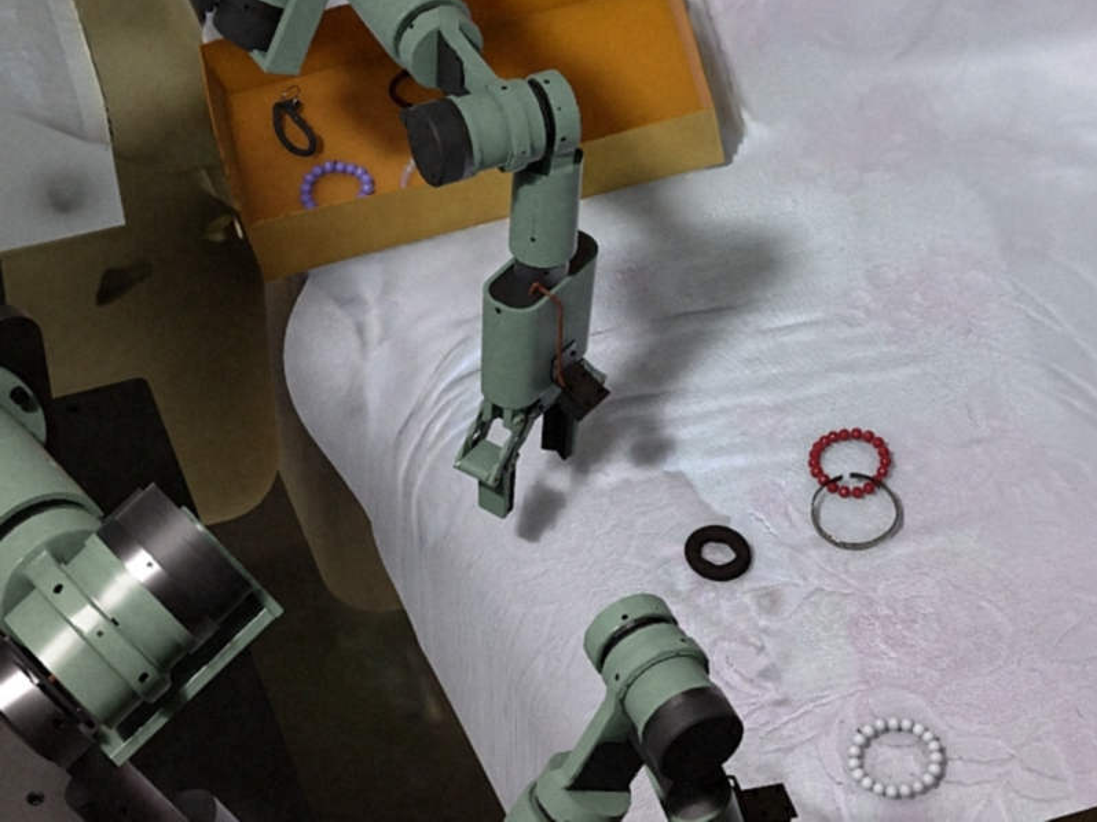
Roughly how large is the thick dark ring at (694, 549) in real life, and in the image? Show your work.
Real size ≈ 4.7 cm
Opposite edges: (684, 553), (750, 553)
Size in pixels = 750 - 684 = 66 px
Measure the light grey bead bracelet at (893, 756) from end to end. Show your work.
Real size ≈ 6.4 cm
Opposite edges: (848, 752), (941, 762)
Size in pixels = √((941 - 848)² + (762 - 752)²) = 94 px
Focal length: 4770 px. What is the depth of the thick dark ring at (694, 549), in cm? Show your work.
Distance from the camera = focal length × real size / size in pixels = 4770 × 4.7 / 66 = 339.7 cm
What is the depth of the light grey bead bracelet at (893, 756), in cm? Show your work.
Distance from the camera = focal length × real size / size in pixels = 4770 × 6.4 / 94 = 324.8 cm
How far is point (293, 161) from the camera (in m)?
3.682
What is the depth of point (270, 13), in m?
3.378
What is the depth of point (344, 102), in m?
3.713
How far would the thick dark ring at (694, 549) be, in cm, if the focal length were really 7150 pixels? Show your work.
Distance from the camera = focal length × real size / size in pixels = 7150 × 4.7 / 66 = 509.2 cm
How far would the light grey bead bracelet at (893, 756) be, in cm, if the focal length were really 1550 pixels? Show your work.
Distance from the camera = focal length × real size / size in pixels = 1550 × 6.4 / 94 = 105.5 cm
